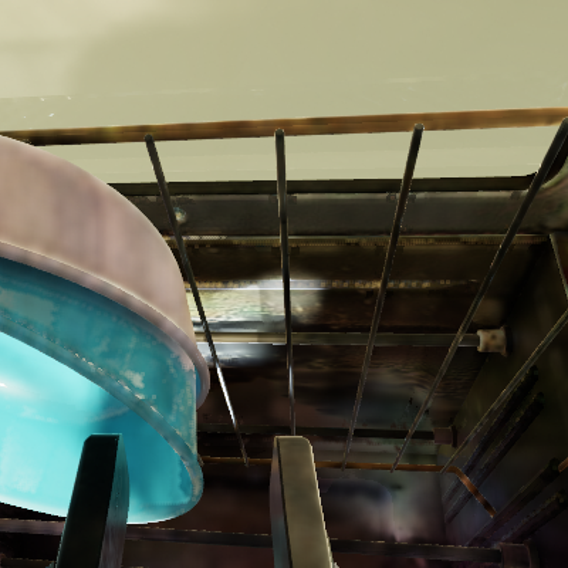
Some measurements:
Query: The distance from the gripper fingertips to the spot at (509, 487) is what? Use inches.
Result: 9.7 inches
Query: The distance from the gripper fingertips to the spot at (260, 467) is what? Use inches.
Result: 15.1 inches
